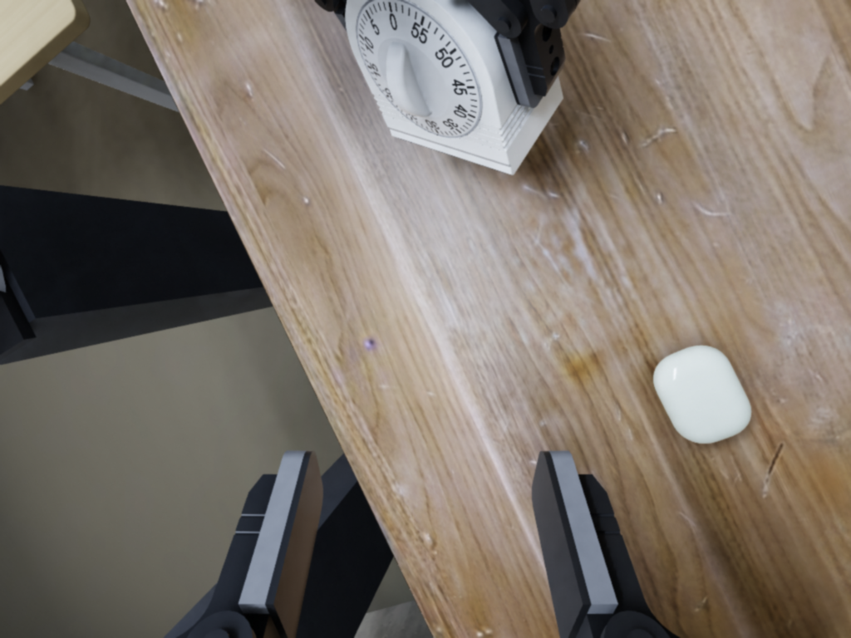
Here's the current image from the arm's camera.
**Question:** Please identify which of the surface at <141, 14> and the surface at <757, 254> is closest to the gripper fingertips.
**Answer:** the surface at <757, 254>

**Question:** Does reaching the small white case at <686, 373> mean moving the hand left or right?
**Answer:** right

**Question:** Would a 2.2 in advance of the TCP along its approach vector fall short of the small white case?
**Answer:** yes

**Question:** Should the jaws be shifted right to match up with the surface at <397, 238>?
**Answer:** no

**Question:** How far ahead, along the approach direction, is the surface at <397, 238> from the gripper fingers? Round it.
**Answer:** roughly 9 in

